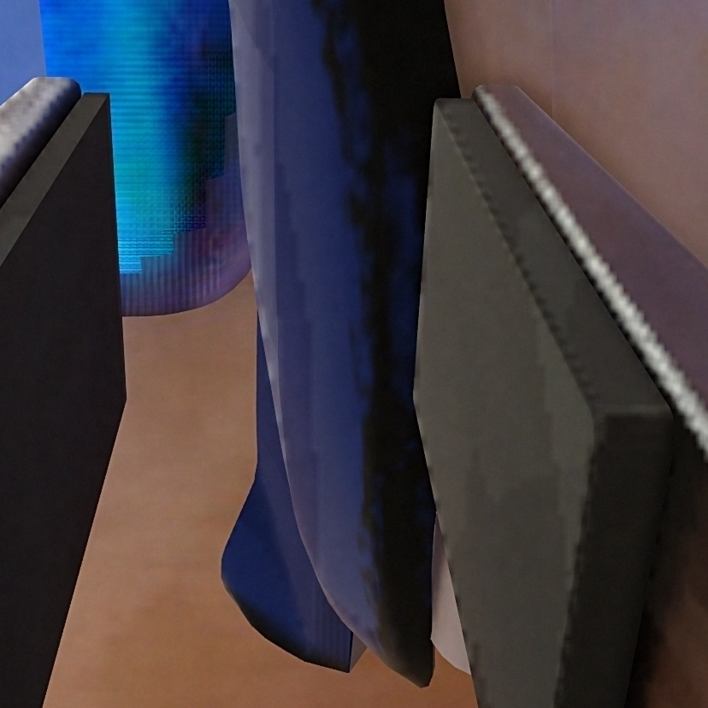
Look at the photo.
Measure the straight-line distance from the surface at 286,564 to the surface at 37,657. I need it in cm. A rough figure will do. 13
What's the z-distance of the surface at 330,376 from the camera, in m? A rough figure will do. 0.12
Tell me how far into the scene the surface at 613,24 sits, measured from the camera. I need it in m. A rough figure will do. 0.10
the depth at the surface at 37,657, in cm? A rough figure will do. 6
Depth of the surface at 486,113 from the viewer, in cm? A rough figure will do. 8
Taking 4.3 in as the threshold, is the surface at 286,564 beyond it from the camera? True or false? True.
